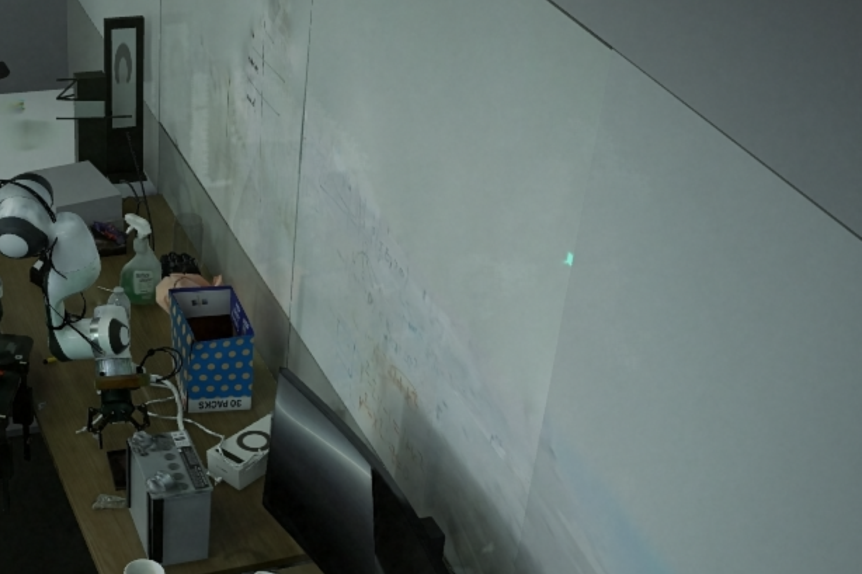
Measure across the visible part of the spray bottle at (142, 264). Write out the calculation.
Actual size ≈ 19.8 cm
Endpoints: (135, 304), (148, 238)
Apparent size = sqrt((148 - 135)^2 + (304 - 238)^2) = 67 px
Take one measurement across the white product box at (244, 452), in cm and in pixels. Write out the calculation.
Actual size ≈ 13.0 cm
Endpoints: (234, 433), (259, 477)
Apparent size = sqrt((259 - 234)^2 + (477 - 433)^2) = 51 px
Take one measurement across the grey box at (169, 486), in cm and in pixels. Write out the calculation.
Actual size ≈ 30.3 cm
Endpoints: (169, 432), (169, 565)
Apparent size = 565 - 432 = 133 px
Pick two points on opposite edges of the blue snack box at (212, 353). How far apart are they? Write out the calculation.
Actual size ≈ 33.3 cm
Endpoints: (209, 286), (216, 410)
Apparent size = sqrt((216 - 209)^2 + (410 - 286)^2) = 124 px
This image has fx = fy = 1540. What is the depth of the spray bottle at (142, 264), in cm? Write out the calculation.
Depth = focal length * actual size / apparent size = 1540 * 19.8 / 67 = 455.1 cm
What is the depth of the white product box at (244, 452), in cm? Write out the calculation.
Depth = focal length * actual size / apparent size = 1540 * 13.0 / 51 = 392.5 cm
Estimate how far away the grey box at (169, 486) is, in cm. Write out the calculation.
Depth = focal length * actual size / apparent size = 1540 * 30.3 / 133 = 350.8 cm
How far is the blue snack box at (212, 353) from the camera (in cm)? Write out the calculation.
Depth = focal length * actual size / apparent size = 1540 * 33.3 / 124 = 413.6 cm
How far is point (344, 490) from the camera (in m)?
3.05
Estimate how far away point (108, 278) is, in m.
4.50
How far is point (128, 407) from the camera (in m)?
3.76
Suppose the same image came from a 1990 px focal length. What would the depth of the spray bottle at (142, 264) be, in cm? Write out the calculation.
Depth = focal length * actual size / apparent size = 1990 * 19.8 / 67 = 588.1 cm
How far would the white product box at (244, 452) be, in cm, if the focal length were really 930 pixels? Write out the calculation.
Depth = focal length * actual size / apparent size = 930 * 13.0 / 51 = 237.1 cm
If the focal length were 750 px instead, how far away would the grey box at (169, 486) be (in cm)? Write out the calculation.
Depth = focal length * actual size / apparent size = 750 * 30.3 / 133 = 170.9 cm
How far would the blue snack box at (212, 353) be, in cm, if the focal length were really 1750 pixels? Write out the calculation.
Depth = focal length * actual size / apparent size = 1750 * 33.3 / 124 = 470.0 cm
